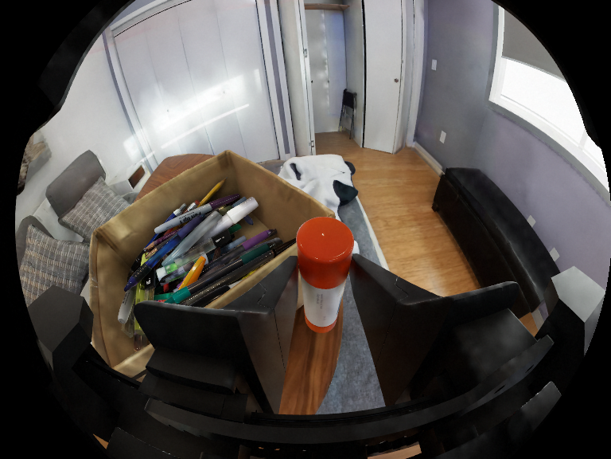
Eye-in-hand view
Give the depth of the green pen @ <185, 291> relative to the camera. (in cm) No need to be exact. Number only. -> 17
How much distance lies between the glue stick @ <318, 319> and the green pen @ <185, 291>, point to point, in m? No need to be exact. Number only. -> 0.13
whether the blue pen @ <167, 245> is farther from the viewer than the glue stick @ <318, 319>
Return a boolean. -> True
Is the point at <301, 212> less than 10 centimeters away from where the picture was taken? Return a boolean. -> False
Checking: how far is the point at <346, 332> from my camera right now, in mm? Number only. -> 643
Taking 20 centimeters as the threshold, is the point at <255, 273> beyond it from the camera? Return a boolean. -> False
